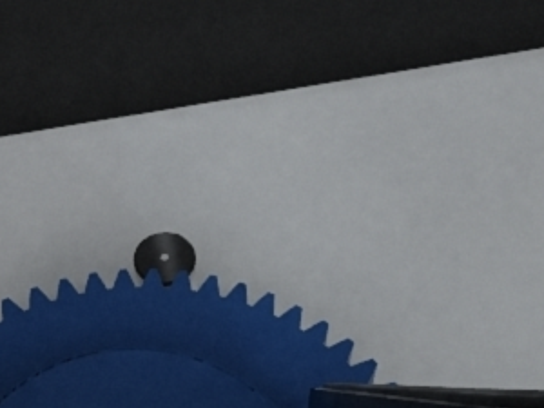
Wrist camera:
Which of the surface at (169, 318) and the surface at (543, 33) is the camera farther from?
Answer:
the surface at (543, 33)
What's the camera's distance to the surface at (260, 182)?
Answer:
0.172 metres
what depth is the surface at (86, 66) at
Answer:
0.191 metres
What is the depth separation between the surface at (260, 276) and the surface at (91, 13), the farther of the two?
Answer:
0.035 metres
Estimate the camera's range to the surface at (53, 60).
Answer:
0.192 metres
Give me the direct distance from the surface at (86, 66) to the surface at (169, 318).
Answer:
0.080 metres
